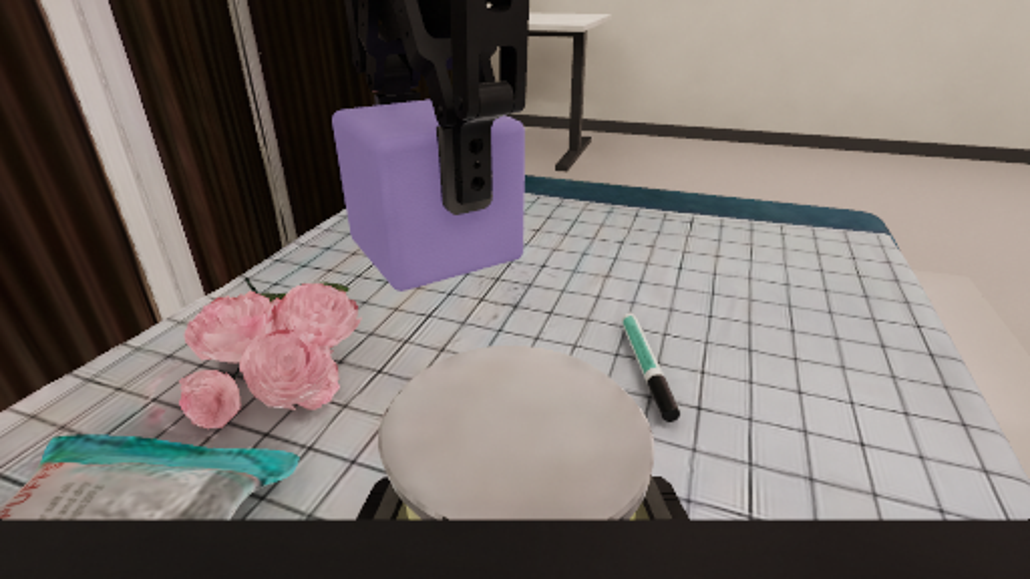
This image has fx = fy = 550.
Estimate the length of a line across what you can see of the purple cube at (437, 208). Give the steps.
Physical span: about 9.1 cm
Endpoints: (425, 100), (446, 279)
Span in the image = sqrt((446 - 425)^2 + (279 - 100)^2) = 180 px
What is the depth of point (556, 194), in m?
0.864
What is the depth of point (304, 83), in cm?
106.1
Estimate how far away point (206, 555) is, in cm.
4.0
